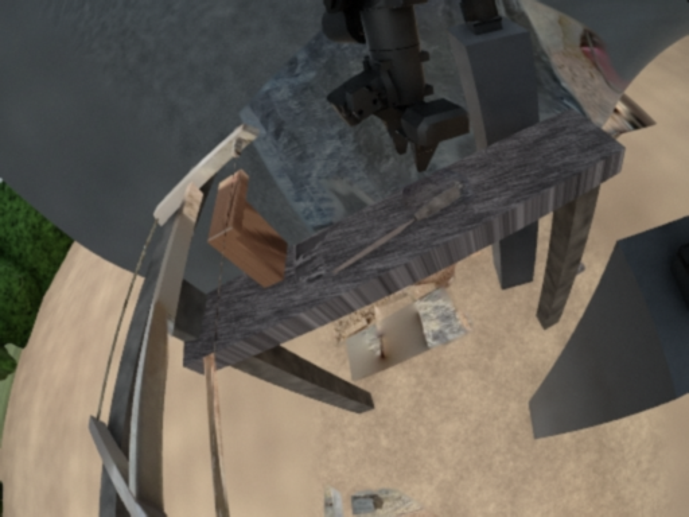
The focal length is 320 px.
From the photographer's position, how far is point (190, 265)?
146.1 centimetres

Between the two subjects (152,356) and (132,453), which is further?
(152,356)

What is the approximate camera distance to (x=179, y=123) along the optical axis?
0.825m

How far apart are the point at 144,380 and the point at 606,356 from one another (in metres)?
0.555

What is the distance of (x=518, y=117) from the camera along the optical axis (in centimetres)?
59.8

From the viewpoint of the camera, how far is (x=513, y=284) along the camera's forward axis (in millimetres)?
1181

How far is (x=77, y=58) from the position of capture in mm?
568

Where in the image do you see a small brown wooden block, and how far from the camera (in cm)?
[255,232], 51.7 cm

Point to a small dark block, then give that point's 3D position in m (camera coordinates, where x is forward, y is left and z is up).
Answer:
(362, 506), at (0.936, -0.067, -0.910)

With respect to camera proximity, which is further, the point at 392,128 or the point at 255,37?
the point at 255,37

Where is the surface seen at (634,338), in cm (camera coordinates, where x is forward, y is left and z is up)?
(19.2, -25.0, -6.9)

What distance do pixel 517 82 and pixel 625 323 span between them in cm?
53.9

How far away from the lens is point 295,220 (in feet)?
4.519

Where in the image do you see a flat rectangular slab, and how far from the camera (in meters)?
(421, 314), 1.292 meters

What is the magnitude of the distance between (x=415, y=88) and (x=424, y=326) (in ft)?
3.555

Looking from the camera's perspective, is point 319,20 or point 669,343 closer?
point 669,343

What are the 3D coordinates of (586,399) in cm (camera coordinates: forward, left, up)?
(33.2, -33.8, -19.7)

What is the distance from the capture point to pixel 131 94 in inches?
28.07

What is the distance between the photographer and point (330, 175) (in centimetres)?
116.2

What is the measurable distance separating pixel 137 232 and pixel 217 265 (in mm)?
466
